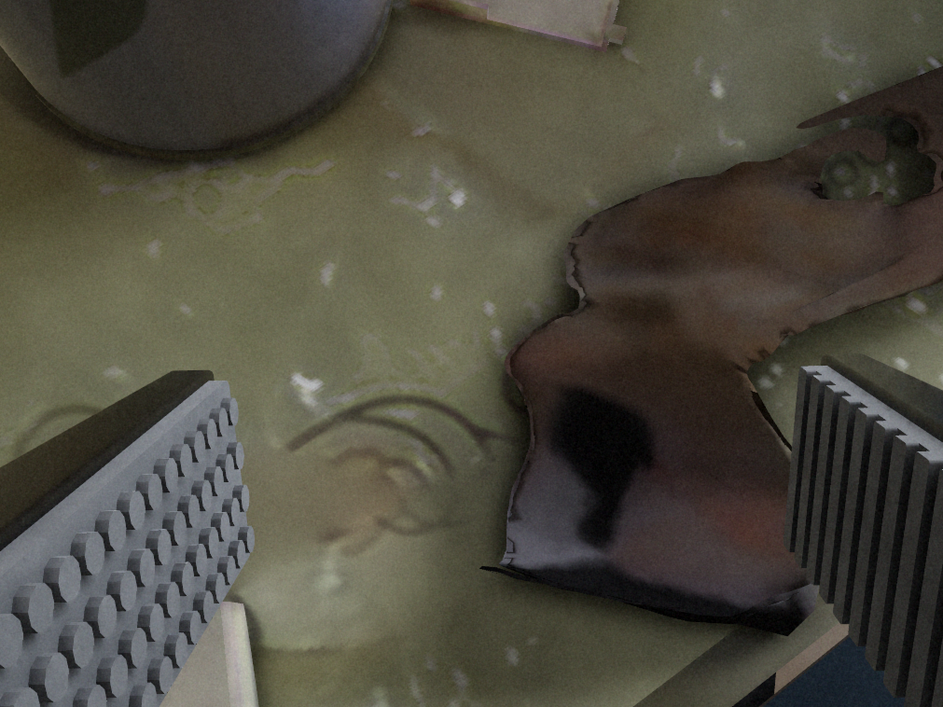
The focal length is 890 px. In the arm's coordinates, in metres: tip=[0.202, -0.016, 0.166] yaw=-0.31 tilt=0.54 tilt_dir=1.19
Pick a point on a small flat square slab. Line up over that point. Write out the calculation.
Small flat square slab: pixel (574, 3)
Where the gripper would land: (496, 540)
Offset right in the picture ≈ 0.023 m
Offset up in the picture ≈ 0.139 m
Picture right, in the arm's axes = (cos(yaw), sin(yaw)) = (cos(-0.31), sin(-0.31)) = (0.952, -0.305)
Picture up, in the arm's axes = (-sin(yaw), cos(yaw)) = (0.305, 0.952)
Move = offset right × picture right + offset up × picture up = 0.023 × (0.952, -0.305) + 0.139 × (0.305, 0.952) = (0.064, 0.125) m
Goal = tip + move = (0.202, -0.016) + (0.064, 0.125) = (0.266, 0.109) m
Distance to move = √(0.064² + 0.125²) = 0.140 m
Lined up before moving (within 0.02 m)? 0.140 ≥ 0.02, so no
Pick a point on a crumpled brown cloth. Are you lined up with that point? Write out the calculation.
Crumpled brown cloth: pixel (650, 520)
Where the gripper would land: (496, 540)
Offset right in the picture ≈ 0.034 m
Offset up in the picture ≈ 0.002 m
Picture right, in the arm's axes = (cos(yaw), sin(yaw)) = (cos(-0.31), sin(-0.31)) = (0.952, -0.305)
Picture up, in the arm's axes = (-sin(yaw), cos(yaw)) = (0.305, 0.952)
Move = offset right × picture right + offset up × picture up = 0.034 × (0.952, -0.305) + 0.002 × (0.305, 0.952) = (0.033, -0.008) m
Goal = tip + move = (0.202, -0.016) + (0.033, -0.008) = (0.235, -0.024) m
Distance to move = √(0.033² + (-0.008)²) = 0.034 m
Lined up (within 0.02 m)? 0.034 ≥ 0.02, so no
